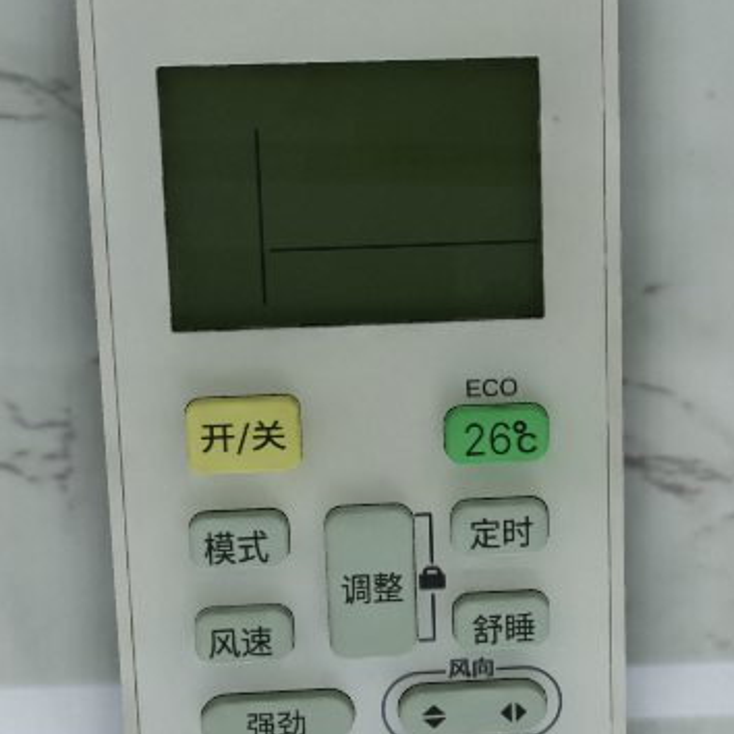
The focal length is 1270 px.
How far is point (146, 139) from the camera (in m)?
0.126
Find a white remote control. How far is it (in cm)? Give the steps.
Pixel: (459, 504)
Edges: (99, 368), (621, 362)
Size in pixels = √((621 − 99)² + (368 − 362)²) = 522 px
Real size ≈ 5.4 cm
Distance from the camera = focal length × real size ÷ size in pixels = 1270 × 5.4 ÷ 522 = 13.1 cm
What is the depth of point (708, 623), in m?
0.155
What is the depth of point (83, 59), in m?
0.126
